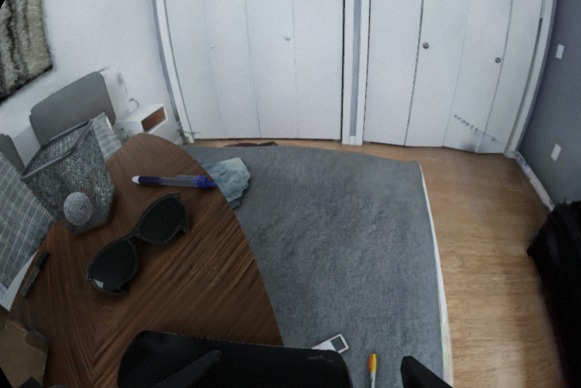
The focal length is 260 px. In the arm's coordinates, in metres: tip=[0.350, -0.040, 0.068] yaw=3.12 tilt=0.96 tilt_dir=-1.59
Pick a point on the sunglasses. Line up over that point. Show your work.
Sunglasses: at (124, 258)
Spot straight below the gripper: (313, 375)
Error right in the picture ≈ -0.182 m
Error up in the picture ≈ 0.073 m
Picture right, in the arm's axes = (cos(yaw), sin(yaw)) = (cos(3.12), sin(3.12)) = (-1.000, 0.022)
Picture up, in the arm's axes = (-sin(yaw), cos(yaw)) = (-0.022, -1.000)
Move = error right × picture right + error up × picture up = -0.182 × (-1.000, 0.022) + 0.073 × (-0.022, -1.000) = (0.180, -0.077) m
New position = tip + move = (0.350, -0.040) + (0.180, -0.077) = (0.530, -0.117) m
Length of the move = √(0.180² + (-0.077)²) = 0.196 m
Lined up to begin with (within 0.02 m)? 0.196 ≥ 0.02, so no
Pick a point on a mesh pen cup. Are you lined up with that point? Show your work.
Mesh pen cup: at (104, 204)
Spot straight below the gripper: (313, 375)
Error right in the picture ≈ -0.265 m
Error up in the picture ≈ 0.142 m
Picture right, in the arm's axes = (cos(yaw), sin(yaw)) = (cos(3.12), sin(3.12)) = (-1.000, 0.022)
Picture up, in the arm's axes = (-sin(yaw), cos(yaw)) = (-0.022, -1.000)
Move = error right × picture right + error up × picture up = -0.265 × (-1.000, 0.022) + 0.142 × (-0.022, -1.000) = (0.262, -0.148) m
New position = tip + move = (0.350, -0.040) + (0.262, -0.148) = (0.612, -0.188) m
Length of the move = √(0.262² + (-0.148)²) = 0.301 m
Lined up (within 0.02 m)? 0.301 ≥ 0.02, so no
